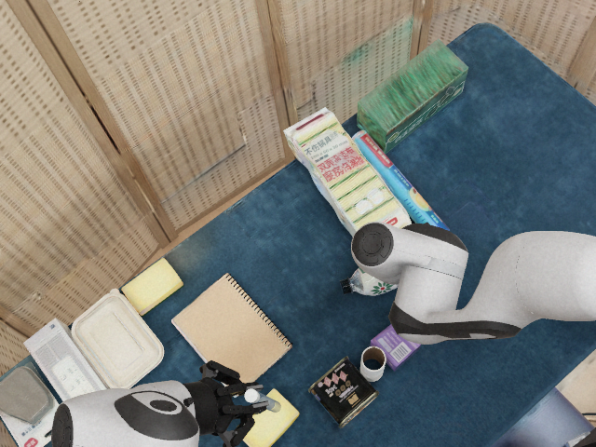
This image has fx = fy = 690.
The estimated width of the black meat tin is 0.09 m.
The vector from the black meat tin located at (353,388) to the green box located at (443,77) has a length of 0.69 m.
For the black meat tin versus the green box located at (443,77), closer to the camera is the black meat tin.
The distance separating the cardboard roll located at (372,374) and the brown spiral notebook located at (230,313) is roughly 0.31 m.
